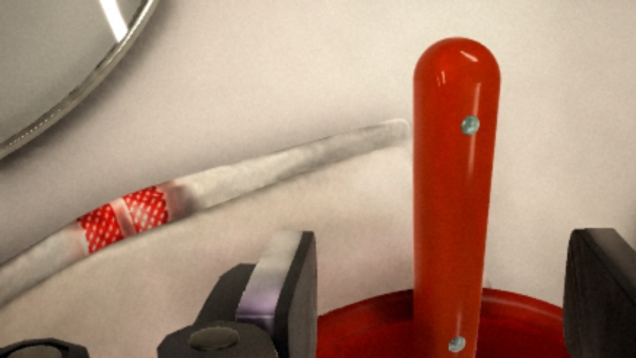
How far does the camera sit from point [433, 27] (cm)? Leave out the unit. 27.7
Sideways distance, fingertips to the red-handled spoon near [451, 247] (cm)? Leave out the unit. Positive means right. 0.4
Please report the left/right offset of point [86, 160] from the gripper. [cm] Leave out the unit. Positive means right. -9.6
